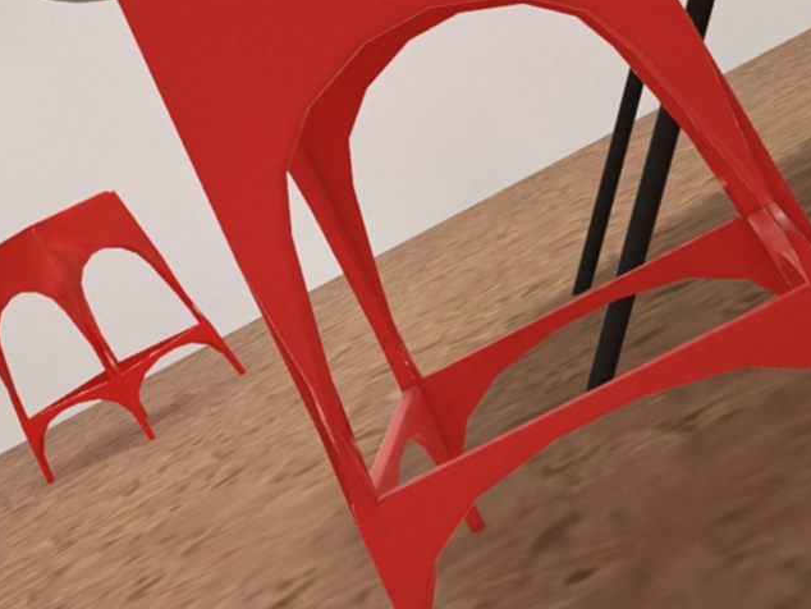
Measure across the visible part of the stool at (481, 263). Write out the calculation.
True size ≈ 29.1 cm
Edge pixels: (281, 355), (759, 137)
Size in the image = √((759 − 281)² + (355 − 137)²) = 525 px
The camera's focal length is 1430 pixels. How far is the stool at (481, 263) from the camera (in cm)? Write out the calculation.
Depth = focal length × true size / size in the image = 1430 × 29.1 / 525 = 79.3 cm
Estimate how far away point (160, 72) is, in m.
0.790
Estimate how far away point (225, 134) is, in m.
0.793
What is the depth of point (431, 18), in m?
1.029
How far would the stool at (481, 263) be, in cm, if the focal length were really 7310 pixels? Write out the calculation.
Depth = focal length × true size / size in the image = 7310 × 29.1 / 525 = 405.2 cm
